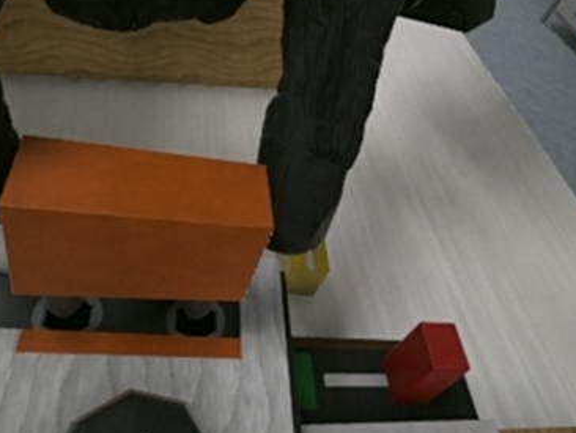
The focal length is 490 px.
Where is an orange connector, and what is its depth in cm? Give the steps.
Pixel: (55, 229)
Opposite edges: (0, 220), (262, 252)
Apparent size = √((262 − 0)² + (252 − 220)²) = 264 px
Actual size ≈ 4.2 cm
Distance = focal length × actual size ÷ apparent size = 490 × 4.2 ÷ 264 = 7.8 cm
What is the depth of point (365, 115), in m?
0.10
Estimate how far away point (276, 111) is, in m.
0.10
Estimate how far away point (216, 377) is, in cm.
10.8
